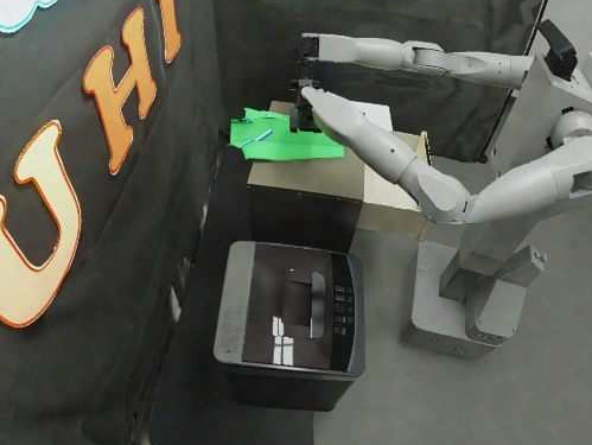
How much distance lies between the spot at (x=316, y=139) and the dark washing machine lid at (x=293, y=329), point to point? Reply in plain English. Roughly 0.62m in a straight line.
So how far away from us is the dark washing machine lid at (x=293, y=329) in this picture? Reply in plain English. Looks like 1.14m.
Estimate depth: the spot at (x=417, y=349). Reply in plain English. 1.81m from the camera.
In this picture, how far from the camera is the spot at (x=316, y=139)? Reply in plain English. It's about 1.26m away.
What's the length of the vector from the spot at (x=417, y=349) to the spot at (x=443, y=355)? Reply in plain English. I'd say 0.15m.
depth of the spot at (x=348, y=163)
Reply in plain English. Depth: 1.24m.
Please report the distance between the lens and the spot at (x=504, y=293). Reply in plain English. 1.53m or so.
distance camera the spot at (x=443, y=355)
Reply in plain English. It's roughly 1.80m from the lens.
